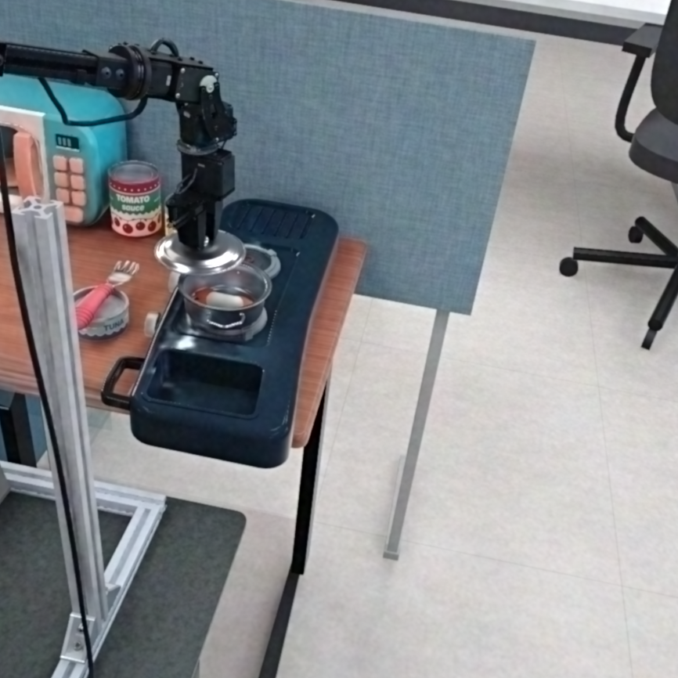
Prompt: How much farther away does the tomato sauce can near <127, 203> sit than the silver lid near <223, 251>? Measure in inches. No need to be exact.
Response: The tomato sauce can near <127, 203> sits 8 inches further back.

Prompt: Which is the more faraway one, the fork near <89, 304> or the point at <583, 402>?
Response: Farther: the point at <583, 402>

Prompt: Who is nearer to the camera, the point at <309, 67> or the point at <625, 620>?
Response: The point at <309, 67> is closer to the camera.

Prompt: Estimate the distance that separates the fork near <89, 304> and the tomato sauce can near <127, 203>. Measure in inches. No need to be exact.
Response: Somewhere around 9 inches.

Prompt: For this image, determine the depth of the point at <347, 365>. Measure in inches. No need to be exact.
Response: It's roughly 79 inches from the lens.

